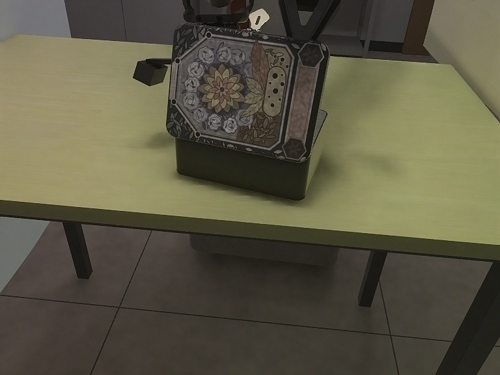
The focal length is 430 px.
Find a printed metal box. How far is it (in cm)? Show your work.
Position in the image: (247, 105)
Opposite edges: (240, 187), (256, 10)
Apparent span = √((256 − 240)² + (187 − 10)²) = 178 px
Real span ≈ 20.2 cm
Distance = focal length × real span / apparent span = 430 × 20.2 / 178 = 48.8 cm
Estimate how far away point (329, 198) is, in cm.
51.5
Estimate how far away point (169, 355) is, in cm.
115.3
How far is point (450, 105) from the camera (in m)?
0.758
